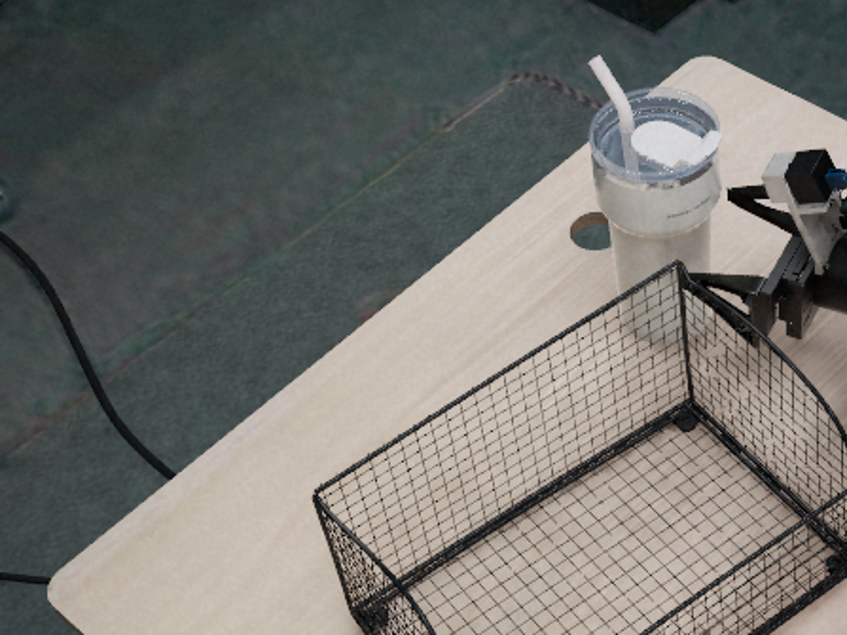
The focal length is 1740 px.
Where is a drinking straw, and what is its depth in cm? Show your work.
Pixel: (595, 63)
Edges: (596, 57), (631, 128)
Apparent size = √((631 − 596)² + (128 − 57)²) = 79 px
Real size ≈ 6.3 cm
Distance from the camera = focal length × real size / apparent size = 1740 × 6.3 / 79 = 138.8 cm
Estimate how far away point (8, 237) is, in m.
2.47
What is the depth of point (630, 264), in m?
1.39
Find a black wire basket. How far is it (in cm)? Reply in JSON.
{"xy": [840, 562], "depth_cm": 128.7}
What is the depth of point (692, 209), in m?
1.33
